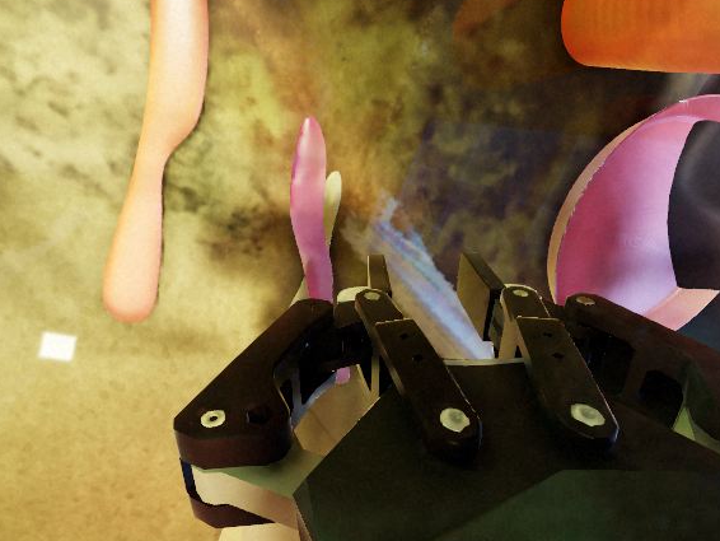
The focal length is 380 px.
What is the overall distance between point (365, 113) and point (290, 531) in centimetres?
25.5

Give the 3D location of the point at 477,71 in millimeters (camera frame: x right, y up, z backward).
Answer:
(65, 110, -210)

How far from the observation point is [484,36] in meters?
0.20

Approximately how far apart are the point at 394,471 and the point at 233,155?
6.66 inches

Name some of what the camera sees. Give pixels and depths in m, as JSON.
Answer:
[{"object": "pink plate", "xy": [622, 185], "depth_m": 0.267}, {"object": "orange knife", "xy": [183, 26], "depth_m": 0.162}, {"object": "pale utensil", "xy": [330, 218], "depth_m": 0.216}]

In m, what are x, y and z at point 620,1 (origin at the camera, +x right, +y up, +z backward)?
(0.118, 0.122, -0.173)

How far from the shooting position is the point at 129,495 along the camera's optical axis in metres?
0.26

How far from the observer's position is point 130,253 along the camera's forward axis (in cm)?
19.1

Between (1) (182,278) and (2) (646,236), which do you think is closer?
(1) (182,278)

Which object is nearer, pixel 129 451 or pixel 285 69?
pixel 285 69

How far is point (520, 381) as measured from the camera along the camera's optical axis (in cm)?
9.2

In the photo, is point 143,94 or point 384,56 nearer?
point 143,94

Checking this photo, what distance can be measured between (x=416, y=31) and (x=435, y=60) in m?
0.02

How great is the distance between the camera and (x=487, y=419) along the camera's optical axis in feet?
0.26

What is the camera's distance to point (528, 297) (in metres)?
0.12

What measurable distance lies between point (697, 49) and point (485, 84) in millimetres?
91

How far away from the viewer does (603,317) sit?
113 mm

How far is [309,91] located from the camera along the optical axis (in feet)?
0.62
